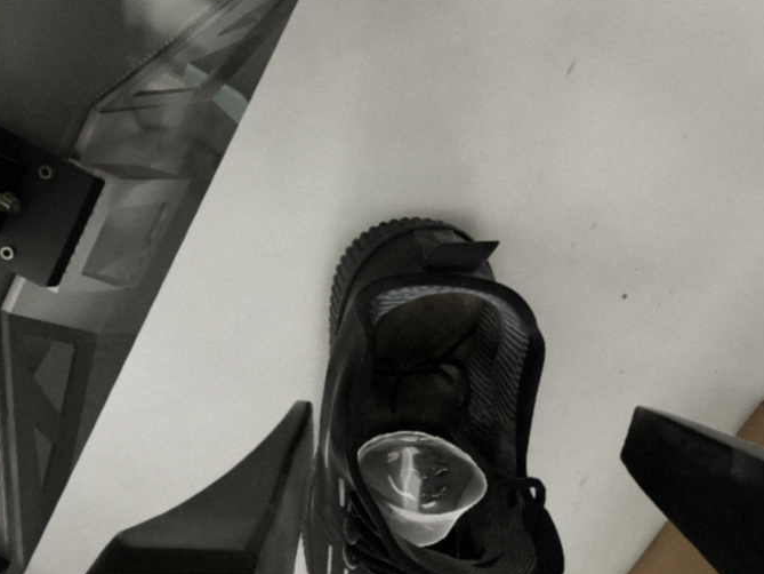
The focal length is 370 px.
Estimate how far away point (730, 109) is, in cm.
20.5
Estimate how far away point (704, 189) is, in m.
0.211
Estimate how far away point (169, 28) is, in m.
0.206
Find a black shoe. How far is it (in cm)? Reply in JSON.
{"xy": [374, 518], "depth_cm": 12.6}
